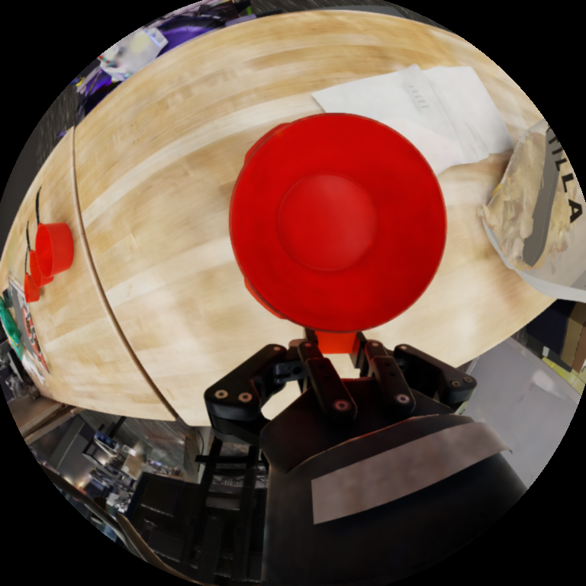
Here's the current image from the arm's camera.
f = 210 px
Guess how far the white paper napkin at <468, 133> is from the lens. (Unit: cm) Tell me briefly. Looks like 14.7 centimeters.
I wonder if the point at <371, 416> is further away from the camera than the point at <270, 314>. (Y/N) N
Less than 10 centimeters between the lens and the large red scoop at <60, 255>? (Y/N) N
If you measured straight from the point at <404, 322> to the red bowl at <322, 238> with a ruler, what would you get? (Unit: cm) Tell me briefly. The distance is about 15.0 centimeters.
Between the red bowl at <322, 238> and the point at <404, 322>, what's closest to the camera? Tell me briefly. The red bowl at <322, 238>, by the look of it.
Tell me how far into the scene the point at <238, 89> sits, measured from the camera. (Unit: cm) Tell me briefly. 15.0 centimeters or so.
